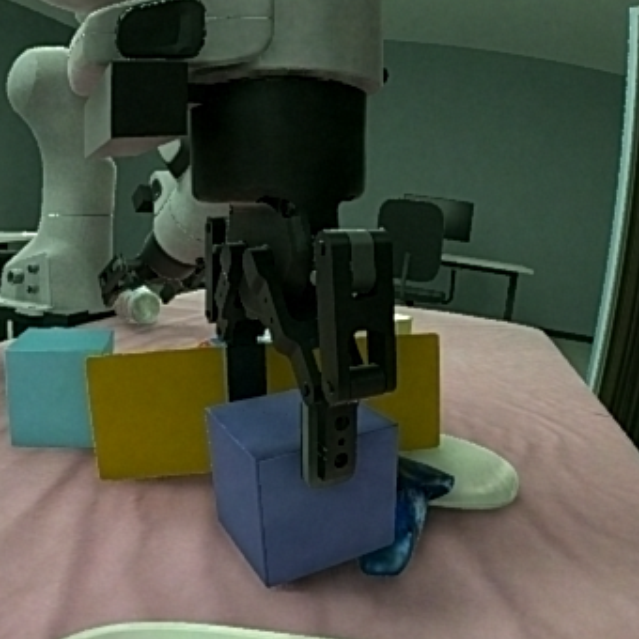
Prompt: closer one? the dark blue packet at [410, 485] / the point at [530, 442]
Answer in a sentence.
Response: Comparing the dark blue packet at [410, 485] and the point at [530, 442], the smaller distance from the camera belongs to the dark blue packet at [410, 485].

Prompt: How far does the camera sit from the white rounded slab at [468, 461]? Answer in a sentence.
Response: The distance from the camera to the white rounded slab at [468, 461] is 0.359 meters.

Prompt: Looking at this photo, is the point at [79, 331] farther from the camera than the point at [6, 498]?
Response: yes

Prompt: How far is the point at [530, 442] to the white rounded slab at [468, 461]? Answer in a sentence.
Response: As the crow flies, the point at [530, 442] to the white rounded slab at [468, 461] is 0.136 meters.

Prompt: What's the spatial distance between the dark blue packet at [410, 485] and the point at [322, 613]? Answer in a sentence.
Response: The dark blue packet at [410, 485] and the point at [322, 613] are 0.116 meters apart.

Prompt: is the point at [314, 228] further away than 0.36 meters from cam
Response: no

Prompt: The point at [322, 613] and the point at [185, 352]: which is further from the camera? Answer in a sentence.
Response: In this photo, of the point at [322, 613] and the point at [185, 352], the more distant one is the point at [185, 352].

